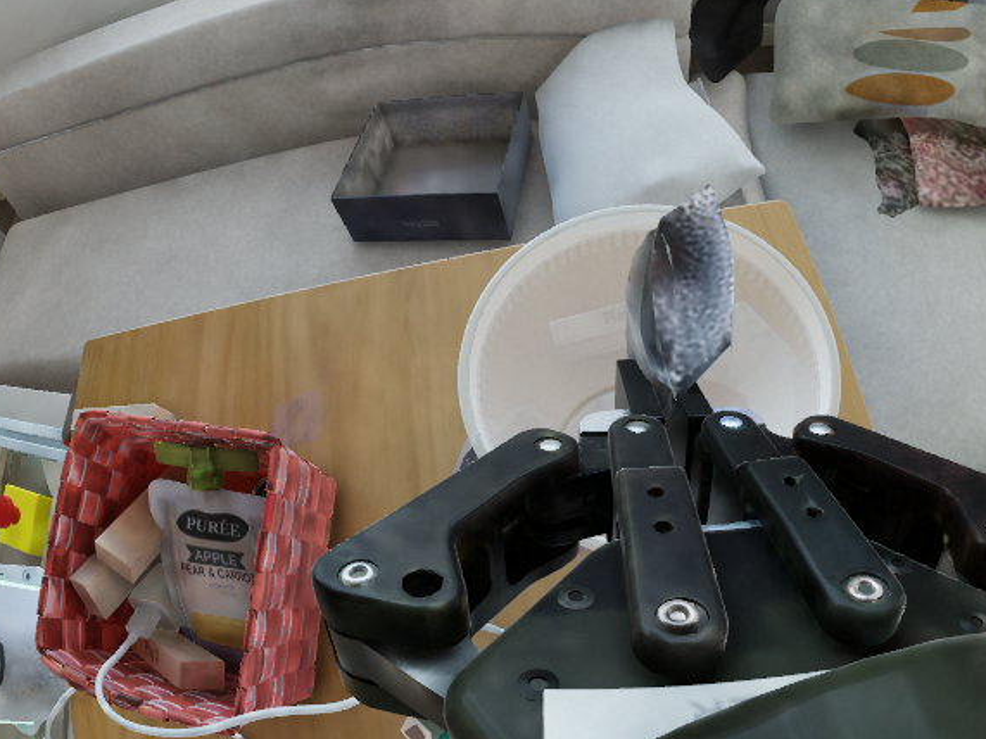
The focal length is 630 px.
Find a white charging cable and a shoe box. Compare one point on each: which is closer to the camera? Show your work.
White charging cable: at (192, 732), depth: about 17.6 cm
Shoe box: at (422, 176), depth: about 118.0 cm
Depths: 17.6 < 118.0
Answer: white charging cable
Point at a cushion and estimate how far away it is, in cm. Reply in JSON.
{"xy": [938, 66], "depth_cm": 92.6}
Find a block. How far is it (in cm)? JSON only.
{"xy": [120, 553], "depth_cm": 23.4}
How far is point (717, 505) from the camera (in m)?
0.115
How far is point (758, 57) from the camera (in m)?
1.726
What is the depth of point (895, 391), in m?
0.823
